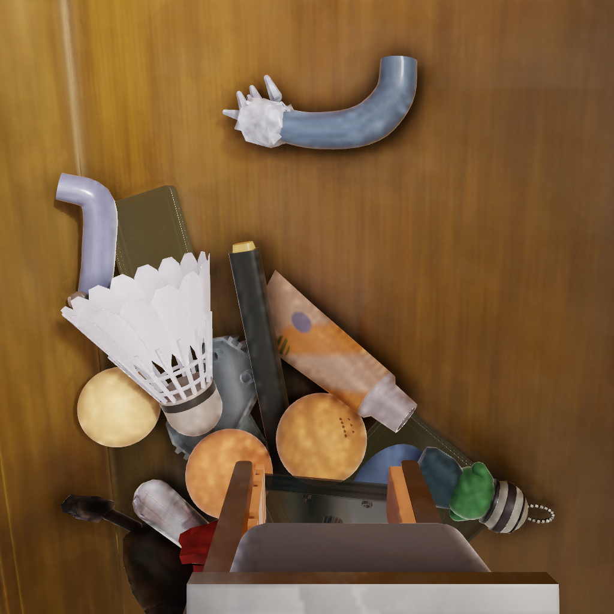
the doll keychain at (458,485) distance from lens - 21 cm
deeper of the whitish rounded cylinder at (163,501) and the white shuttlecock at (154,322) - The whitish rounded cylinder
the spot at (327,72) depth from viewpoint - 22 cm
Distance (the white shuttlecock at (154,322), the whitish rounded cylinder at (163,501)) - 11 cm
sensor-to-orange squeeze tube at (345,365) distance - 22 cm
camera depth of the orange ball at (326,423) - 21 cm
